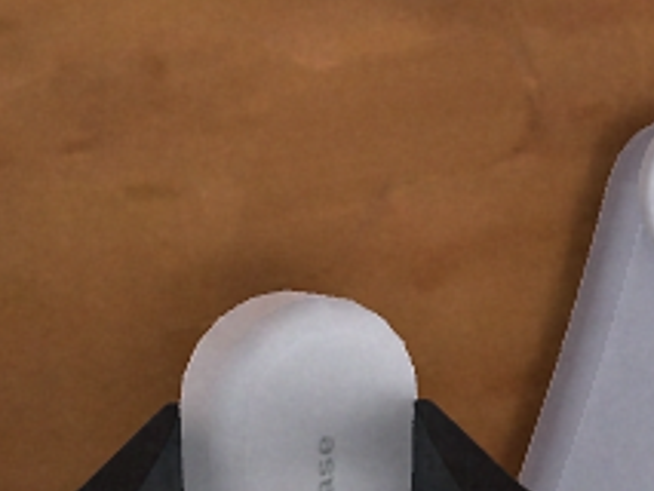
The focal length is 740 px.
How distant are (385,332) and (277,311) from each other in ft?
0.055

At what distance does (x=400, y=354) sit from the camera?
0.109 metres

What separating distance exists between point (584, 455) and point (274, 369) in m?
0.070

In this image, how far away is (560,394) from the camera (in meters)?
0.134

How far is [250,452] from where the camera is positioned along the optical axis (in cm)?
9.6

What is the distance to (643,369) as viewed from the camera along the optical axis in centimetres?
13.1

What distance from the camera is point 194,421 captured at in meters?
0.101

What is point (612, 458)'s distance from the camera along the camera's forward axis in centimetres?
13.2

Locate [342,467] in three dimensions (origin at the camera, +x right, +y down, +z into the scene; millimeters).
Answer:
(2, 32, 104)

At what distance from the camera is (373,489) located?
0.107 meters

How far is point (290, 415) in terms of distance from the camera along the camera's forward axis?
9.9 cm

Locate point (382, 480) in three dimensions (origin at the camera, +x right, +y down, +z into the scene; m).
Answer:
(0.008, 0.035, 0.108)
